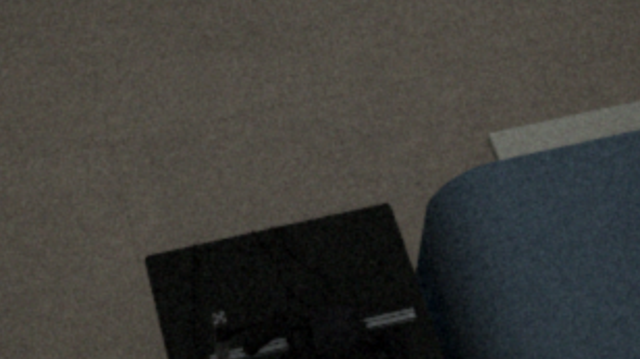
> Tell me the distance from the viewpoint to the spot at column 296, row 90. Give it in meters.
3.76 m
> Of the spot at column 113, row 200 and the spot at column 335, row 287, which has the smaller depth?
the spot at column 335, row 287
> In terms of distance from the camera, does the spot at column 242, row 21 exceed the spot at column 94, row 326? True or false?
true
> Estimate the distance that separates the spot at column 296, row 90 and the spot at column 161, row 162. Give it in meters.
0.43 m
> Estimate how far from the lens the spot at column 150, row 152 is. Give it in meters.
3.63 m
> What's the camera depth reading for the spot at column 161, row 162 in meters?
3.61 m
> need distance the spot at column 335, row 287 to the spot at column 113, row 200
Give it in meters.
1.04 m
